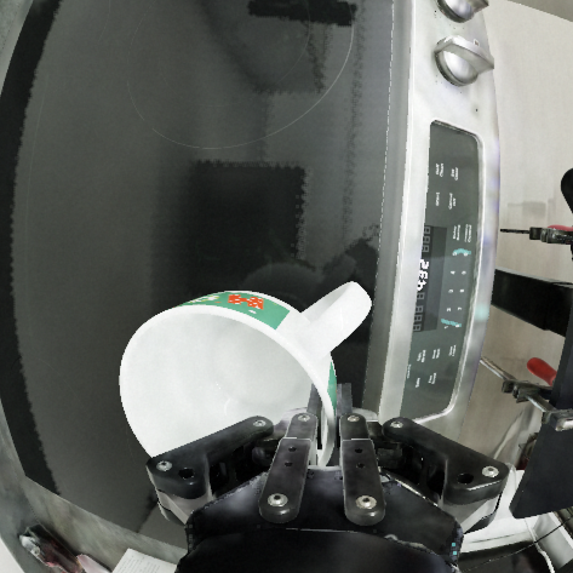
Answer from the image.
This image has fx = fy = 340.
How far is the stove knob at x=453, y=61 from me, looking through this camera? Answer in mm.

About 226mm

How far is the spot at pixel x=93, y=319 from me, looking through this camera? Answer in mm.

About 326mm

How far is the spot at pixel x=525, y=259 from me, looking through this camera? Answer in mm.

About 1077mm

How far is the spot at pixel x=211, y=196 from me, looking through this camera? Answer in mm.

About 284mm

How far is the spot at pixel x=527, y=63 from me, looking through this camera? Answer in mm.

About 928mm

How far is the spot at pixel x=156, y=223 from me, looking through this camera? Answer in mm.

About 296mm

